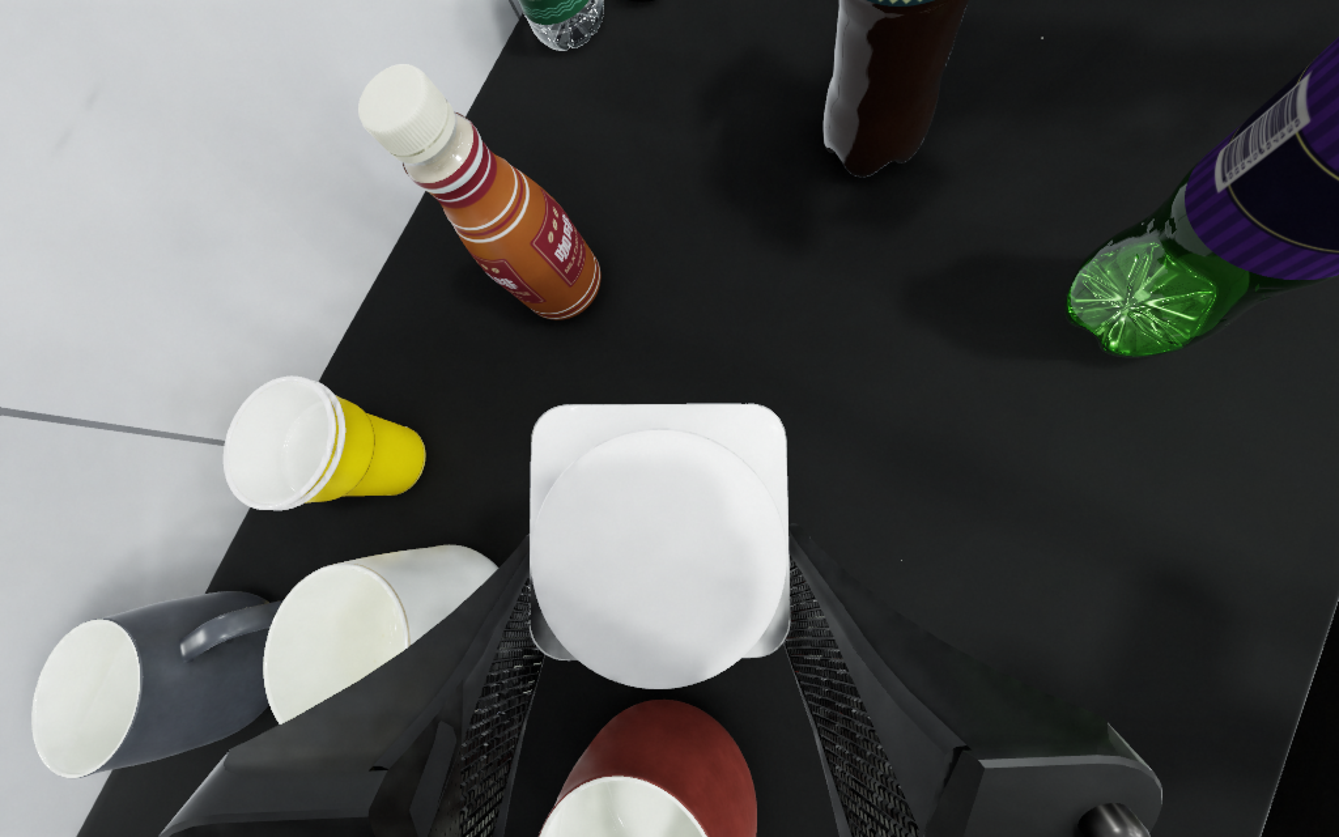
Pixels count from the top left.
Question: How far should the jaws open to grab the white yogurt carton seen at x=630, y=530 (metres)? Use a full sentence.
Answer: The white yogurt carton seen at x=630, y=530 is roughly 0.040 m across.

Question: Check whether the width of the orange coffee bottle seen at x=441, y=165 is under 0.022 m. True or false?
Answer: False

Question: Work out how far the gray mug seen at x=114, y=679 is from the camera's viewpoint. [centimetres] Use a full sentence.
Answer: The gray mug seen at x=114, y=679 appears at a camera distance of 31.1 cm.

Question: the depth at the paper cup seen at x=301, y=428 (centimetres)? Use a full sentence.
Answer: The estimated depth of the paper cup seen at x=301, y=428 from the camera is 31.3 cm.

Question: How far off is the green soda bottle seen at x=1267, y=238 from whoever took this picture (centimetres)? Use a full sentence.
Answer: Seen from the camera, the green soda bottle seen at x=1267, y=238 lies at a depth of 16.3 cm.

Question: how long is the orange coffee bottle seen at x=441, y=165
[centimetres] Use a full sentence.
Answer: Taking its longest dimension, the orange coffee bottle seen at x=441, y=165 measures about 15.6 cm.

